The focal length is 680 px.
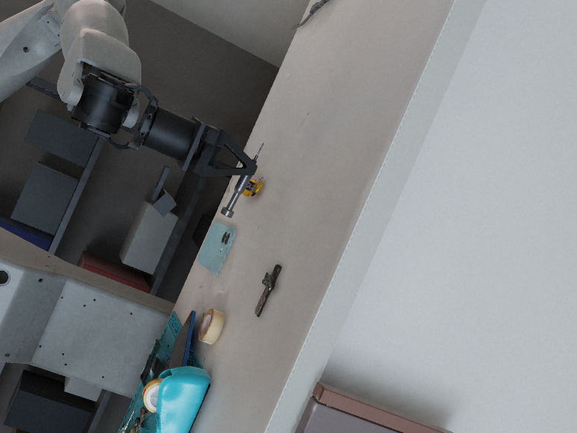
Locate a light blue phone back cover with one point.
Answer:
(215, 261)

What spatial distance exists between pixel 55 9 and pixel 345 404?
2.989 ft

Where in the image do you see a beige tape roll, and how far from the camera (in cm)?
(212, 322), 92.4 cm

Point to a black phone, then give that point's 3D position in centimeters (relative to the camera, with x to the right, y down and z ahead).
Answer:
[182,348], at (-15.7, 19.4, 100.1)

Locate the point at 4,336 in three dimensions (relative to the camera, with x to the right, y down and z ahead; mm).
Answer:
(-513, 217, 1222)

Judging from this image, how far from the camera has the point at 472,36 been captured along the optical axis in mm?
707

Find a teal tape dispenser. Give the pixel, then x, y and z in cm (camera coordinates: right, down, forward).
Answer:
(184,395), at (-13.3, 22.9, 86.8)

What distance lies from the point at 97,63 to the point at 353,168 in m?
0.384

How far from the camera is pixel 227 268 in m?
1.026

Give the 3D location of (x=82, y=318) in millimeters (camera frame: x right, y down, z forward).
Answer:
(-398, 197, 1307)

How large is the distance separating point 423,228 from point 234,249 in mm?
393

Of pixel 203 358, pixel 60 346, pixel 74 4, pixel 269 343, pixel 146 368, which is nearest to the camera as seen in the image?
pixel 269 343

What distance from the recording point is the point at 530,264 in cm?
75.9

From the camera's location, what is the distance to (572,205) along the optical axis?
76.7cm

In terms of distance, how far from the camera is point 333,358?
0.700 meters

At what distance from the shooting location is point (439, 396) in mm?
744

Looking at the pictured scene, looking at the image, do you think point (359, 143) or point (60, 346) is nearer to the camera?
point (359, 143)

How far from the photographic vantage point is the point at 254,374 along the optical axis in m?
0.760

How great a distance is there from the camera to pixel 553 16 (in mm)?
733

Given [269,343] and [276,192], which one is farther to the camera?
[276,192]

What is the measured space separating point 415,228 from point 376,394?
179 mm
